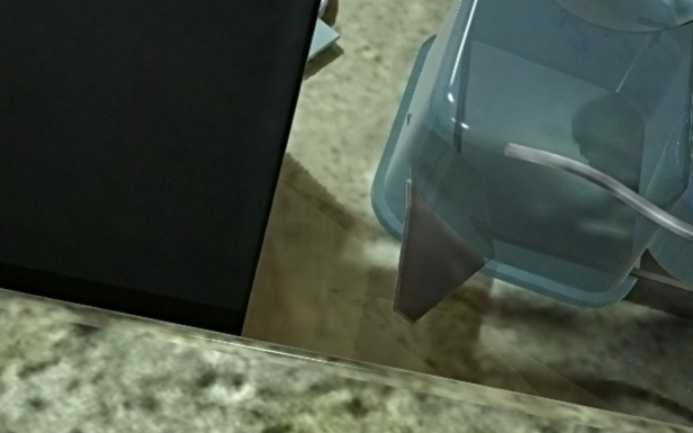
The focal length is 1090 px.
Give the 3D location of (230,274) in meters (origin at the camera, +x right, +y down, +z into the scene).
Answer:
(-0.043, 0.022, 0.405)

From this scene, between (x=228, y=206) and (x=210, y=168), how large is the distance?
0.63 inches

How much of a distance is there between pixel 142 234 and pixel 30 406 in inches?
3.18

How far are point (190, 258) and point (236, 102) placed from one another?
62 millimetres

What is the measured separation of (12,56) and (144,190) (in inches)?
2.61

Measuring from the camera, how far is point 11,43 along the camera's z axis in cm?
37.1

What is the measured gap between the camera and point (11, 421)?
0.339 meters

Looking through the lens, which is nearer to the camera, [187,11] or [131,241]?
[187,11]

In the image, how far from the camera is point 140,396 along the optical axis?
0.354 metres

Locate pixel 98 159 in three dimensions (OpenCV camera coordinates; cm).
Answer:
(-8.9, -2.1, 38.7)

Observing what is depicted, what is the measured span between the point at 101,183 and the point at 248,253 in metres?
0.059

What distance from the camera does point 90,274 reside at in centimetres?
40.2

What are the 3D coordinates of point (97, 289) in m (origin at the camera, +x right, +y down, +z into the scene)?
(-0.093, 0.027, 0.404)

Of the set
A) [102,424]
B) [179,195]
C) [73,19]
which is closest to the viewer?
[102,424]

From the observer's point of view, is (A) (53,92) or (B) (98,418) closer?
(B) (98,418)

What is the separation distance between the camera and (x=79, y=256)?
0.399 m

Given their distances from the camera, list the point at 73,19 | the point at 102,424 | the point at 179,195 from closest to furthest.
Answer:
the point at 102,424 < the point at 73,19 < the point at 179,195

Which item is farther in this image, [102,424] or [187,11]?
[187,11]

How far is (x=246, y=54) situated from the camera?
37.7cm

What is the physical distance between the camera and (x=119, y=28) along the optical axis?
1.219 ft

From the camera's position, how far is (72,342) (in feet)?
1.176

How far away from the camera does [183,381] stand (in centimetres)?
36.0

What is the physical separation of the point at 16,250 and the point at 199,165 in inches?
2.99
